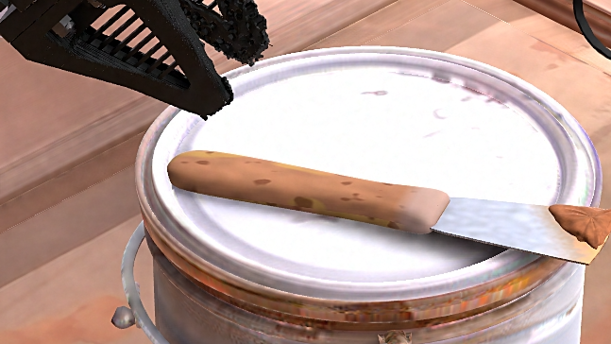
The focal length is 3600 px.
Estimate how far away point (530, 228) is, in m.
1.400
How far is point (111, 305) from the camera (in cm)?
170.9
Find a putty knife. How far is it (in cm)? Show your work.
Position in the image: (288, 185)
Edge pixels: (169, 177), (608, 236)
Size in pixels = √((608 - 169)² + (236 - 177)²) = 443 px
True size ≈ 17.9 cm
Distance = focal length · true size / size in pixels = 3600 · 17.9 / 443 = 145.5 cm
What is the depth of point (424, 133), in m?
1.463
